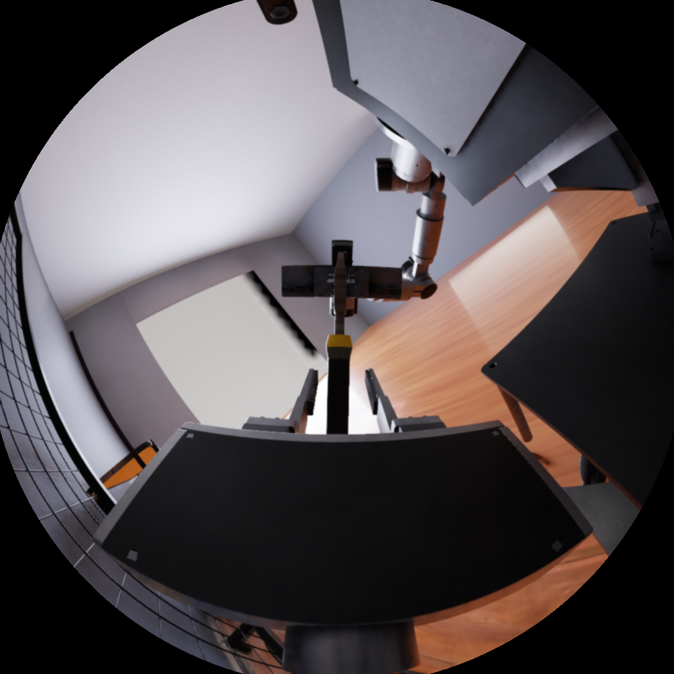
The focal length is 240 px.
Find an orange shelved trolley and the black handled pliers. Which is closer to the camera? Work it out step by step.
Orange shelved trolley: at (138, 456), depth: about 48.9 cm
Black handled pliers: at (337, 420), depth: about 18.8 cm
Comparison: 18.8 < 48.9
Closer: black handled pliers
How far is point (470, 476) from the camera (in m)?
0.068
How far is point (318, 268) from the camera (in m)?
0.291
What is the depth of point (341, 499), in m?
0.065
